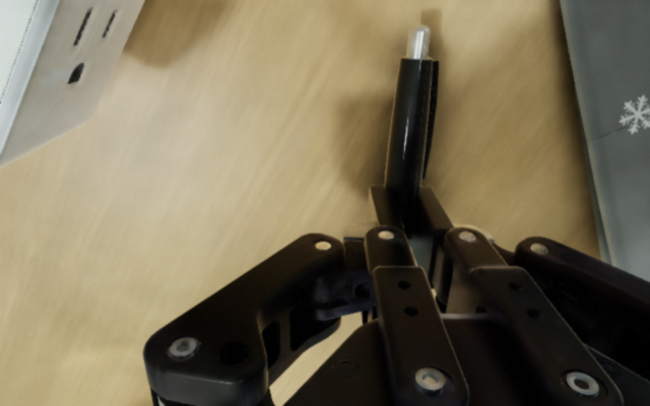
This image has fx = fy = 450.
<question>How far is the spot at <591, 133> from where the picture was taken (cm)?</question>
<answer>16.0</answer>
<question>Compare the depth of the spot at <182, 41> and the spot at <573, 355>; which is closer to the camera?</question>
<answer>spot at <573, 355></answer>
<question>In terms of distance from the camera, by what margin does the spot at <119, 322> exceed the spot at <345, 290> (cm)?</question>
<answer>8.1</answer>
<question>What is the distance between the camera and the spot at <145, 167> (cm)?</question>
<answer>17.4</answer>
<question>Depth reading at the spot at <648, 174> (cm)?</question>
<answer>16.6</answer>
